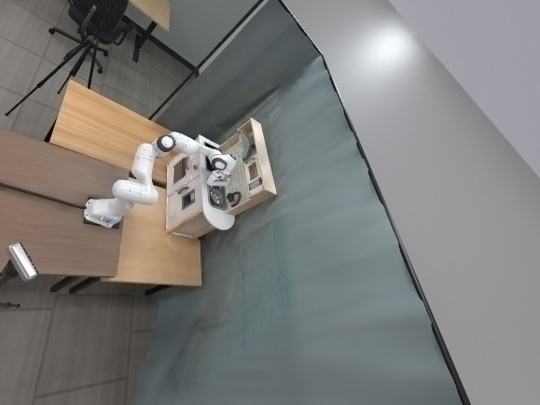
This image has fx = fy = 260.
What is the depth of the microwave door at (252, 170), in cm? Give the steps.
Real span: about 25.2 cm
Edge pixels: (250, 157), (256, 192)
Span in the image = sqrt((256 - 250)^2 + (192 - 157)^2) = 36 px
Depth = focal length * real span / span in the image = 260 * 25.2 / 36 = 182.0 cm
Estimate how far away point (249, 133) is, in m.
2.087
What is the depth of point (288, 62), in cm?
210.9
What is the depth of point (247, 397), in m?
1.296
